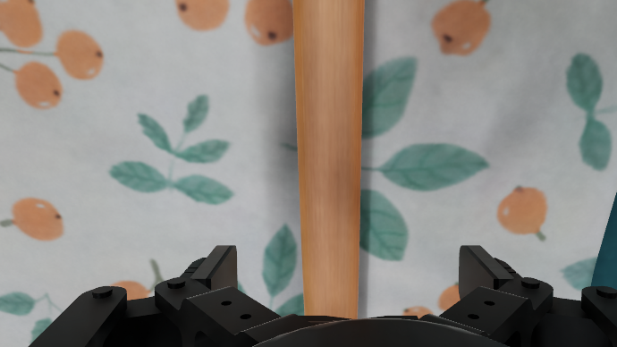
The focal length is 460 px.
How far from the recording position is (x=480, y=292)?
0.373ft

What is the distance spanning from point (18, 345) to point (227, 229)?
0.149m

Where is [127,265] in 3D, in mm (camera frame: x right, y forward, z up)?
(-93, 247, -47)

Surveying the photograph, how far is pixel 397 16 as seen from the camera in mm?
181

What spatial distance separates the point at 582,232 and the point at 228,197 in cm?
17.8

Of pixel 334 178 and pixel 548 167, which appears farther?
pixel 548 167

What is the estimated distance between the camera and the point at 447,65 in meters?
0.190

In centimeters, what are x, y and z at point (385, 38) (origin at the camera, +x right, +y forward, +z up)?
(3.2, 18.6, 5.6)

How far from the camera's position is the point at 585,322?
121 millimetres

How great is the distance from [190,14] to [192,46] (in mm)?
13

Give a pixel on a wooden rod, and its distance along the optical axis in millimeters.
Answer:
[332,141], 180 millimeters

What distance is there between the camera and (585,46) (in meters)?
0.183

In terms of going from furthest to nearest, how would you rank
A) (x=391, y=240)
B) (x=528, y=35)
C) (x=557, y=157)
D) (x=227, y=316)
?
(x=391, y=240), (x=557, y=157), (x=528, y=35), (x=227, y=316)

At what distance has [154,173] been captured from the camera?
0.724 ft

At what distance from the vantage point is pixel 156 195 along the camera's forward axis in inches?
8.91

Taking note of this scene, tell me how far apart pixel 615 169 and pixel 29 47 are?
10.43 inches

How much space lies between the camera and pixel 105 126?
210mm

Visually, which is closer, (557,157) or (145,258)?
(557,157)
